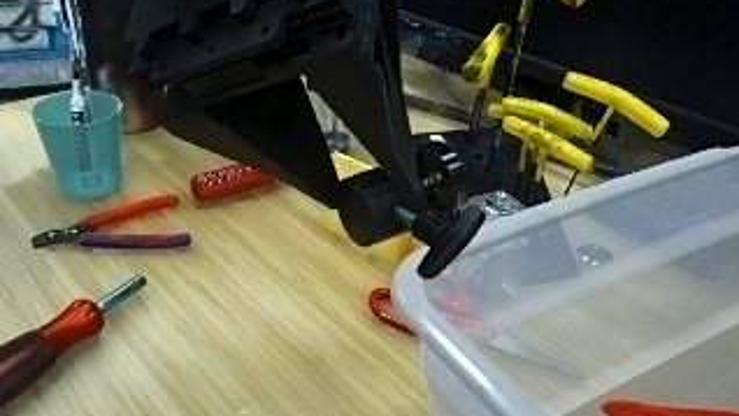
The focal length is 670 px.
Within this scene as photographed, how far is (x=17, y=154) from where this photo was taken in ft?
2.19

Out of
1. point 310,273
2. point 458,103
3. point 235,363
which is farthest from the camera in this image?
point 458,103

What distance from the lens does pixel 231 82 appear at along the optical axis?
203mm

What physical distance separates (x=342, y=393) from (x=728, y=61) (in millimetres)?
452

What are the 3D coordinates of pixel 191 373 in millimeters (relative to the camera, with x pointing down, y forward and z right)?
(109, 437, -118)

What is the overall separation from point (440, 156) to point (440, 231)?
0.144 ft

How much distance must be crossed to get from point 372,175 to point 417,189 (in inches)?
0.70

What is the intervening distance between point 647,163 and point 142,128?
1.809 feet

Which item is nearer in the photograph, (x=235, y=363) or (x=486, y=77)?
(x=235, y=363)

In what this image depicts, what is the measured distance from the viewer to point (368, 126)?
0.708 feet

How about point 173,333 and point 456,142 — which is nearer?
point 173,333

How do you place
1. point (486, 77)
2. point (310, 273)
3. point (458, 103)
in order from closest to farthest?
point (310, 273), point (486, 77), point (458, 103)

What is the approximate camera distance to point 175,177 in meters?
0.65

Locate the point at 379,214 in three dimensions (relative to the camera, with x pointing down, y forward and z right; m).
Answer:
(0.003, 0.251, 0.004)

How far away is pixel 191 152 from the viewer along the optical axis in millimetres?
697

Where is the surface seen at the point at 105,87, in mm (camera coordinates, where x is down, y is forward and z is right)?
(-127, 690, -277)

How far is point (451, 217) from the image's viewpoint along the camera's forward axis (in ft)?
1.98

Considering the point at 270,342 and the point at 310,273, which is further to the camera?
the point at 310,273

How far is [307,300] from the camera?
1.668 ft

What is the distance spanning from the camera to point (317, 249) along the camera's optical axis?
565mm

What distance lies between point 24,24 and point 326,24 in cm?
78.6

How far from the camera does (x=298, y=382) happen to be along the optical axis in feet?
1.44

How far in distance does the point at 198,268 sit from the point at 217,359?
0.10 meters
